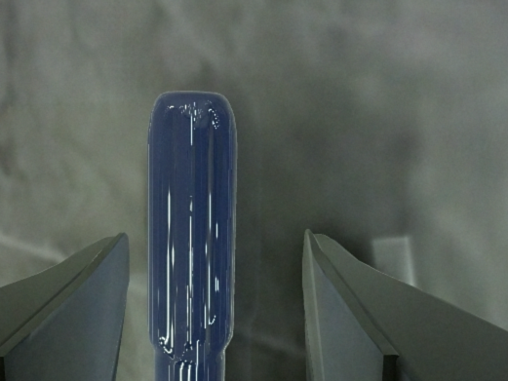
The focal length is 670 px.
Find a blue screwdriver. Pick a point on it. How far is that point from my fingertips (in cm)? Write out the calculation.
Where the fingertips would meet: at (213, 308), depth ≈ 15.1 cm
Blue screwdriver: at (193, 165), depth ≈ 13.9 cm
Ahead = object depth − fingertip depth = 13.9 − 15.1 = -1.2 cm
Right of the fingertips ≈ -0.4 cm
Down from the fingertips ≈ -3.2 cm
Distance = √(ahead² + right² + down²) = √((-1.2)² + (-0.4)² + (-3.2)²) = 3.4 cm
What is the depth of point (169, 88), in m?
0.159
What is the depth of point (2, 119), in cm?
17.6
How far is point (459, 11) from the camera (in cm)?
13.5
